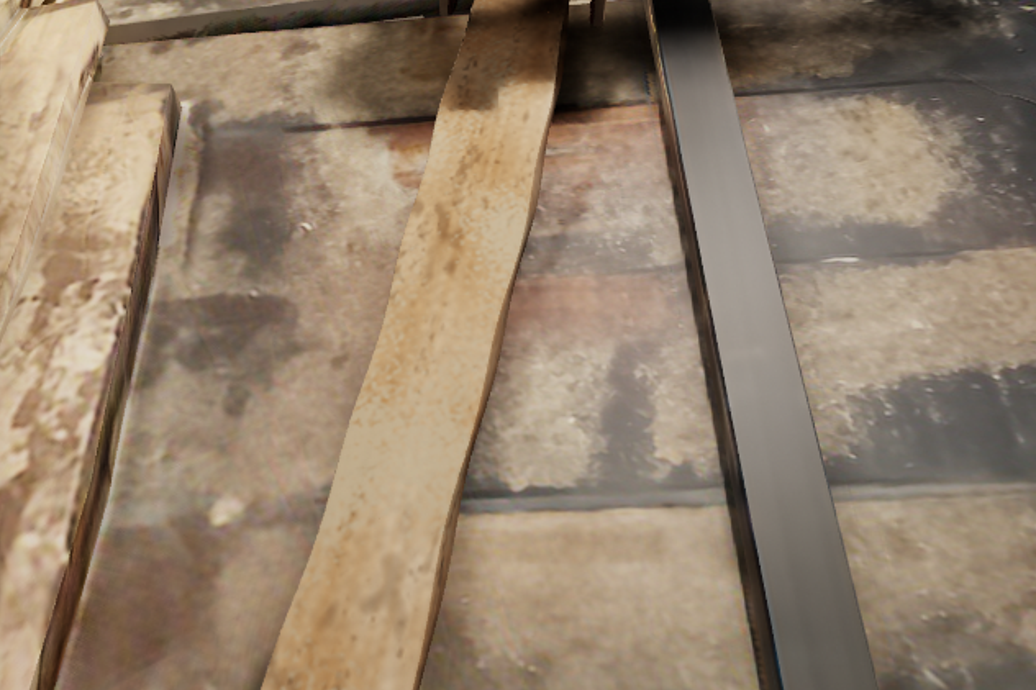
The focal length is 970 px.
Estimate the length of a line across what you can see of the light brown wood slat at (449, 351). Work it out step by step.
Actual size ≈ 6.1 cm
Edges: (380, 330), (498, 366)
Size in the image = √((498 - 380)² + (366 - 330)²) = 123 px
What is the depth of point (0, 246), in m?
0.525
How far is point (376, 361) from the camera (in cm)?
47.3
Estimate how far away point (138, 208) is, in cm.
55.4
